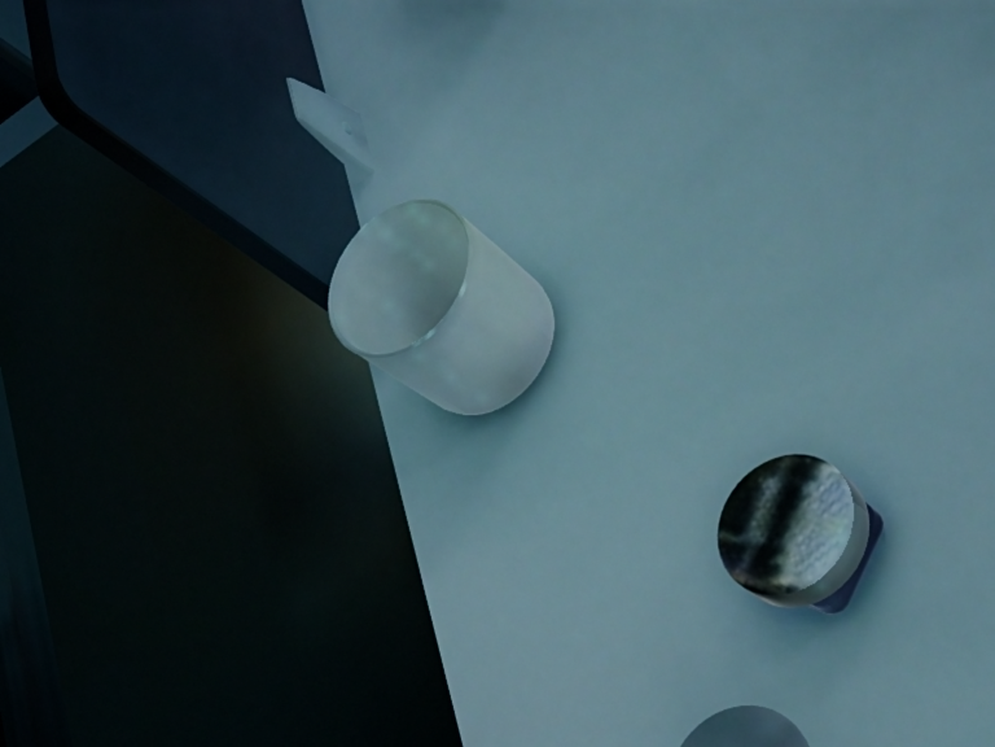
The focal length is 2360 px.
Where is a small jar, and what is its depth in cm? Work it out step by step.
Pixel: (767, 536)
Edge pixels: (728, 497), (865, 566)
Size in the image = sqrt((865 - 728)^2 + (566 - 497)^2) = 153 px
Actual size ≈ 6.3 cm
Depth = focal length * actual size / size in the image = 2360 * 6.3 / 153 = 97.2 cm
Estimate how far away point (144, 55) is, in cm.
107.8
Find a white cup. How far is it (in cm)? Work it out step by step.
Pixel: (447, 284)
Edge pixels: (354, 237), (525, 387)
Size in the image = sqrt((525 - 354)^2 + (387 - 237)^2) = 227 px
Actual size ≈ 10.7 cm
Depth = focal length * actual size / size in the image = 2360 * 10.7 / 227 = 111.2 cm
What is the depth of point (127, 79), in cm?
104.9
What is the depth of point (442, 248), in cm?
113.2
